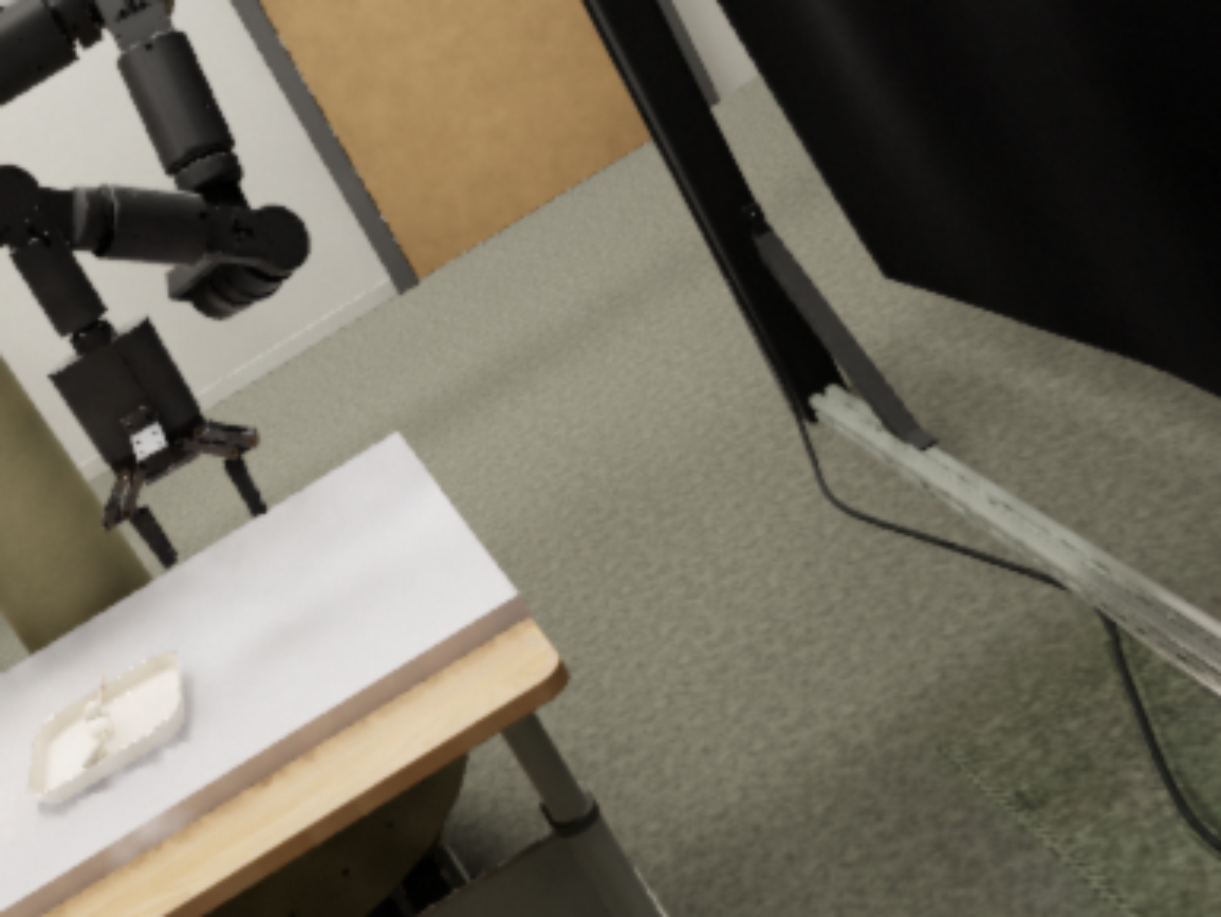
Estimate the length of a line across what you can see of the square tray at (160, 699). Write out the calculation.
Actual size ≈ 14.9 cm
Edge pixels: (28, 775), (180, 686)
Size in the image = √((180 − 28)² + (775 − 686)²) = 176 px
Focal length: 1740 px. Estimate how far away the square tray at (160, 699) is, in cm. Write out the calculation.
Distance = focal length × actual size ÷ size in the image = 1740 × 14.9 ÷ 176 = 147.3 cm
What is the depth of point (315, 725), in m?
1.34
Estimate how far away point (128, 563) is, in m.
1.87
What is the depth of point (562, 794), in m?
1.44
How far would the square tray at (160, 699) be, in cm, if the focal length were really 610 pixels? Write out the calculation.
Distance = focal length × actual size ÷ size in the image = 610 × 14.9 ÷ 176 = 51.6 cm
